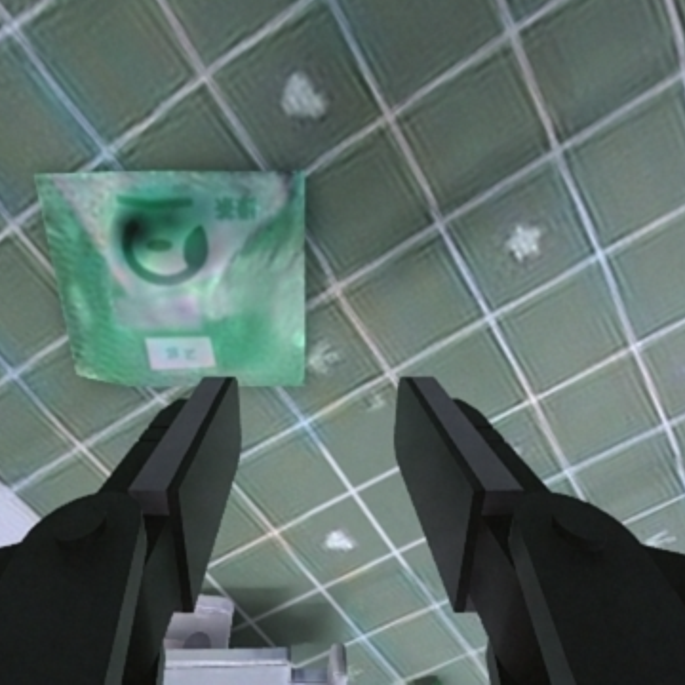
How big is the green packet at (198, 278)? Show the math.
Actual size ≈ 10.2 cm
Endpoints: (55, 278), (303, 278)
Size in pixels = 303 - 55 = 248 px
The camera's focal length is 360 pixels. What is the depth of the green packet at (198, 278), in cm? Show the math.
Distance from the camera = focal length × actual size / size in pixels = 360 × 10.2 / 248 = 14.8 cm
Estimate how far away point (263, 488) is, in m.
0.184
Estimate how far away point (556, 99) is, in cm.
13.4
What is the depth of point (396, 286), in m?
0.154
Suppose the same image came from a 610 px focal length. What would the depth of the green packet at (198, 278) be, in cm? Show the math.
Distance from the camera = focal length × actual size / size in pixels = 610 × 10.2 / 248 = 25.1 cm
